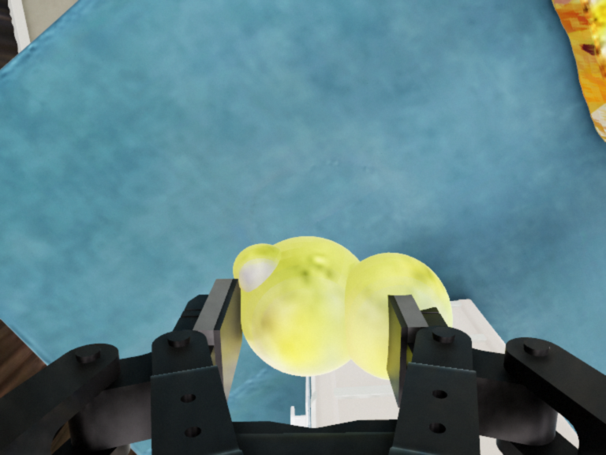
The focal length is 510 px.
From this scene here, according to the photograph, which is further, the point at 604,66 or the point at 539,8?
the point at 539,8

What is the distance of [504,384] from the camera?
10.6cm

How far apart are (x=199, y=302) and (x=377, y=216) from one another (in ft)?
0.951

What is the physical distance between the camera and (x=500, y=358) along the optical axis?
115 mm

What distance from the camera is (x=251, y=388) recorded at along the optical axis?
458 mm

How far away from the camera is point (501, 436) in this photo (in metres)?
0.110

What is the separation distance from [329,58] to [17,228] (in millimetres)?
287

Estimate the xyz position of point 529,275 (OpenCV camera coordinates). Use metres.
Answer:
(0.192, 0.040, 0.434)

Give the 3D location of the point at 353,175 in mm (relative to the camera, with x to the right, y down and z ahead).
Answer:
(41, -42, 412)

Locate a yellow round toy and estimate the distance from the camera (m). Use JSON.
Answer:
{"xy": [303, 323], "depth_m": 0.144}

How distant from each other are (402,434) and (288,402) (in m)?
0.407

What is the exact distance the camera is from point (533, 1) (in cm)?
38.1

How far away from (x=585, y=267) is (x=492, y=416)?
0.380m

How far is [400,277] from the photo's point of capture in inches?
5.60

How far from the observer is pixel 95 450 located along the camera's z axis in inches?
4.26

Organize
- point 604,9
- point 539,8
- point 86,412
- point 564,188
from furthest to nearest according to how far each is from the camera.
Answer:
1. point 564,188
2. point 539,8
3. point 604,9
4. point 86,412

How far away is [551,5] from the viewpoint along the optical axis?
382 mm

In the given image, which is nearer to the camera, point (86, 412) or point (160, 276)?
point (86, 412)
